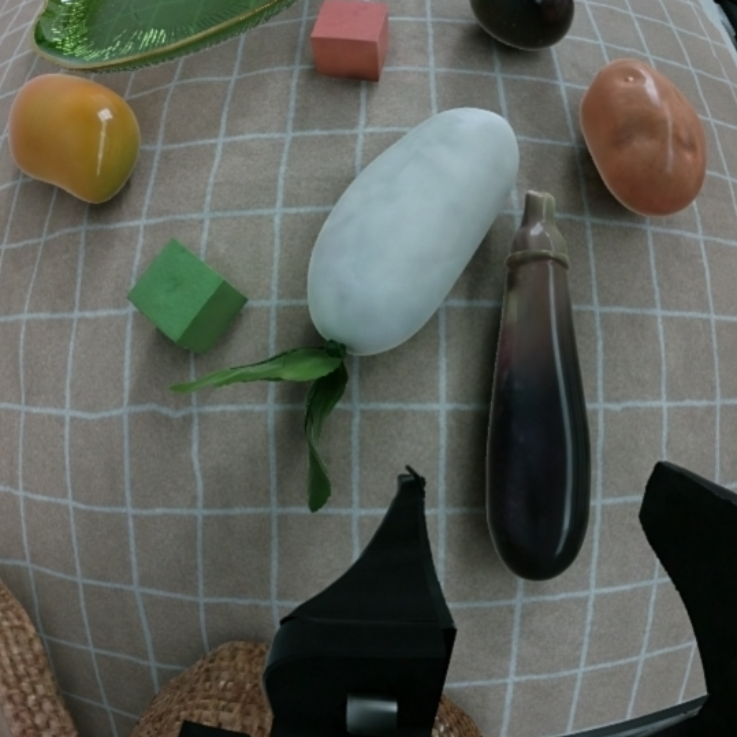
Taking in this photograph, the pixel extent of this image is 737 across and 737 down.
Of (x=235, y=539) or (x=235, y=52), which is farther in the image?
(x=235, y=52)

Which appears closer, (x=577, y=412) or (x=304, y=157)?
(x=577, y=412)

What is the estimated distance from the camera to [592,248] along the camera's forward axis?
0.676 ft

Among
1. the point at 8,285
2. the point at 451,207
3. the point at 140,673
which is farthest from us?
the point at 8,285

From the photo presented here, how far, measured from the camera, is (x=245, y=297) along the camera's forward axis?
0.667 ft

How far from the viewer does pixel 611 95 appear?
16.3 centimetres

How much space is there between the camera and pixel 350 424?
20.2 centimetres

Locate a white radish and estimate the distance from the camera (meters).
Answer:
(394, 255), 0.154 meters

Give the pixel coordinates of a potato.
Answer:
(658, 129)

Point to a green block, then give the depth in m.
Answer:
[197, 294], 0.175 m

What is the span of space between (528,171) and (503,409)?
12.8cm

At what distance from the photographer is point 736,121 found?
0.213 meters

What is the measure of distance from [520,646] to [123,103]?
349mm

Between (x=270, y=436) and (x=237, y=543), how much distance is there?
5.5 cm

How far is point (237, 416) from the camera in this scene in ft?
0.670

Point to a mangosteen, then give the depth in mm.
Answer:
(517, 15), 182 mm

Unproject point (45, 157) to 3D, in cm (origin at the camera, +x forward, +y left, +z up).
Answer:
(17.7, 16.9, 10.9)

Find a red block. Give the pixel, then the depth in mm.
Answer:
(335, 43), 191 mm

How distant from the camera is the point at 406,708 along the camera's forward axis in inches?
1.86

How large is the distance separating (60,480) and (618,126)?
32.9 centimetres

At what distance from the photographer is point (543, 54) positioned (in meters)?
0.220

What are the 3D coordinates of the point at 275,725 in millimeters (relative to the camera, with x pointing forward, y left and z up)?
(49, 14, -50)

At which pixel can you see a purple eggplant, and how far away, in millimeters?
(538, 398), 165 millimeters
